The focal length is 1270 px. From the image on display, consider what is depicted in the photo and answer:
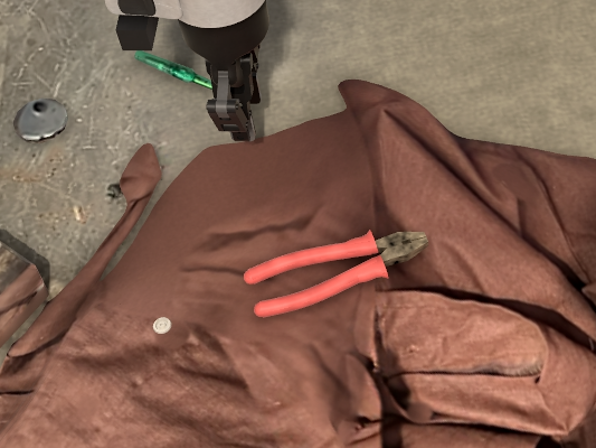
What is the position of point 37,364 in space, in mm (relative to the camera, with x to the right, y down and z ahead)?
(-234, 126, 1145)

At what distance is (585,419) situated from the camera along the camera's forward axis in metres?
1.022

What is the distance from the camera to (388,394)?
1.053 m

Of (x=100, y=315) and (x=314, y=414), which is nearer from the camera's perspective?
(x=314, y=414)

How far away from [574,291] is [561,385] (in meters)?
0.092

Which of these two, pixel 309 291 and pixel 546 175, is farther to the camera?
pixel 546 175

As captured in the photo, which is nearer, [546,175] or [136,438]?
[136,438]

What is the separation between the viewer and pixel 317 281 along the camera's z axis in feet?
3.680

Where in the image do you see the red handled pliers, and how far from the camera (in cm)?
(363, 245), 112.1 cm

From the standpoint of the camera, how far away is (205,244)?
117.7 cm

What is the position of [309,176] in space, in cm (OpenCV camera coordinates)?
(1.1, -4.5, 120.1)

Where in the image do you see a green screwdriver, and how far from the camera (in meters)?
[189,75], 1.330 meters

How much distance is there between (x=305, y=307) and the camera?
110.8 cm

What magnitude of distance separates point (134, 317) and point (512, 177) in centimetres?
37.0

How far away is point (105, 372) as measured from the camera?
3.626 ft

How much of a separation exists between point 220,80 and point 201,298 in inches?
7.84

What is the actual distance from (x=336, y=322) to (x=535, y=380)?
177mm

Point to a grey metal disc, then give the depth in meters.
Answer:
[29,121], 1.331 meters

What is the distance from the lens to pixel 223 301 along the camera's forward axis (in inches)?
44.43

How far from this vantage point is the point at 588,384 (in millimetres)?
1036
